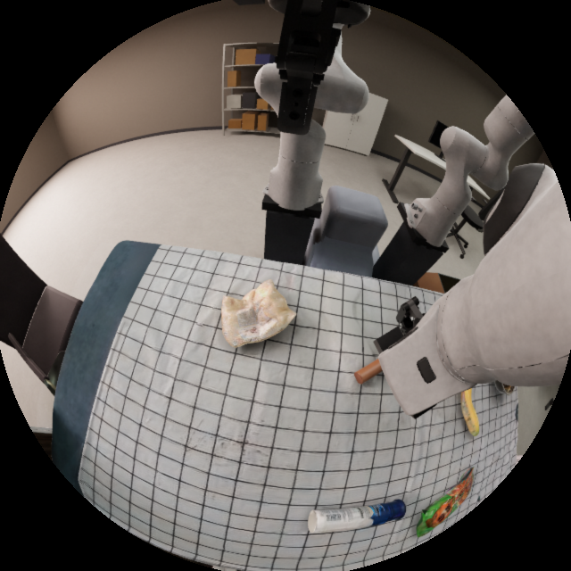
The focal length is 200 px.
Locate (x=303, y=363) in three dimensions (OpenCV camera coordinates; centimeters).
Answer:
(3.3, 13.9, 34.0)

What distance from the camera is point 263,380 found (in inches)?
12.45

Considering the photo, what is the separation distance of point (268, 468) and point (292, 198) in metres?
0.602

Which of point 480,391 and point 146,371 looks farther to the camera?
point 480,391

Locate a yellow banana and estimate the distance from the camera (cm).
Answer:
(470, 411), 26.2 cm

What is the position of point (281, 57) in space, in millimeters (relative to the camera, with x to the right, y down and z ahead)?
(-2, -112, 53)

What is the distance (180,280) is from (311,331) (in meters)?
0.294

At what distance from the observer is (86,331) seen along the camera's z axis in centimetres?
29.7

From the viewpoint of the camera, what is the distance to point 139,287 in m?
0.376

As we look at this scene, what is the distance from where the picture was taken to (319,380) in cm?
32.7

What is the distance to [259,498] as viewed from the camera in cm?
19.7

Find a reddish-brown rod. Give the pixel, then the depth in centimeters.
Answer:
(359, 375), 31.4 centimeters

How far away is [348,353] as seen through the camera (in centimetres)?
35.2

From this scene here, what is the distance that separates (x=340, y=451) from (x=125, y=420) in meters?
0.394

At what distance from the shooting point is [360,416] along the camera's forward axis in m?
0.294

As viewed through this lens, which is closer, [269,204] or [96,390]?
[96,390]

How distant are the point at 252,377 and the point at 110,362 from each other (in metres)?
0.302

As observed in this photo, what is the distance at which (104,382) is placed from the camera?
25.3cm
